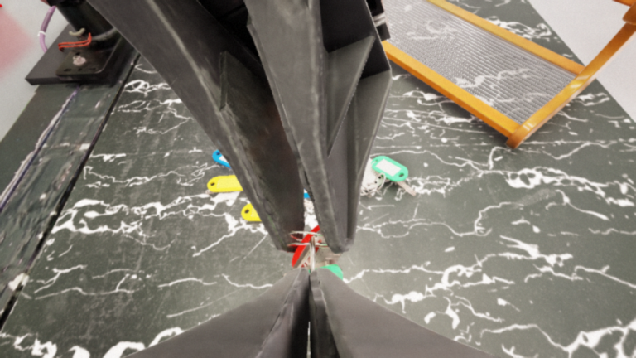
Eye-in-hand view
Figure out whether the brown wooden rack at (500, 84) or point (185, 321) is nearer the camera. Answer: Point (185, 321) is the nearer one.
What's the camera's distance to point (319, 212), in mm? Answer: It's roughly 88 millimeters from the lens.
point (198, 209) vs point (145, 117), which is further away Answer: Point (145, 117) lies farther out.
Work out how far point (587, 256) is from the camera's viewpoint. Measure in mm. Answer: Approximately 268 millimeters.
